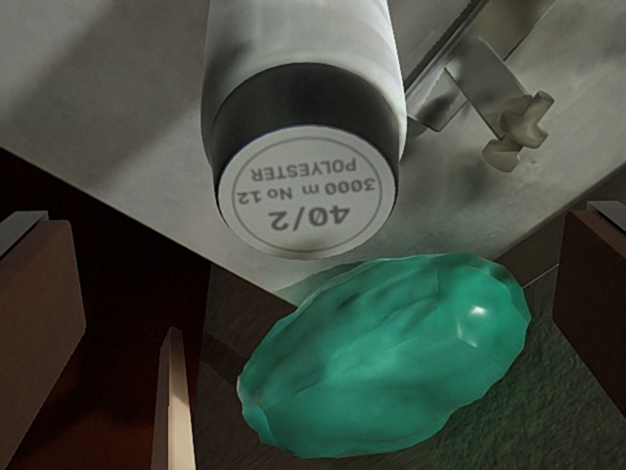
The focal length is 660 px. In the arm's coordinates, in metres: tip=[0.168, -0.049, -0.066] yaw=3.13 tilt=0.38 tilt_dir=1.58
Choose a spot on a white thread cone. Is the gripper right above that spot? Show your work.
White thread cone: pixel (306, 79)
Going straight down, the gripper lands at: (312, 136)
Offset right in the picture: about -0.001 m
Offset up in the picture: about 0.004 m
Picture right, in the arm's axes = (cos(yaw), sin(yaw)) = (cos(3.13), sin(3.13)) = (-1.000, 0.012)
Picture up, in the arm's axes = (-sin(yaw), cos(yaw)) = (-0.012, -1.000)
Move = offset right * picture right + offset up * picture up = -0.001 * (-1.000, 0.012) + 0.004 * (-0.012, -1.000) = (0.001, -0.004) m
Goal = tip + move = (0.168, -0.049) + (0.001, -0.004) = (0.169, -0.053) m
Length of the move = sqrt(0.001^2 + (-0.004)^2) = 0.004 m
Lined up (within 0.02 m)? 0.004 < 0.02, so yes
